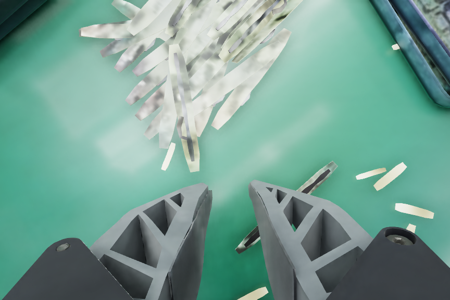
How far away from the fingertips is the surface at (282, 155)? Answer in centimeters. Answer in a sentence.
It measures 4.3 centimeters.
Is the surface at (432, 83) less than 20 centimeters from where the fingers end? (yes/no)
yes
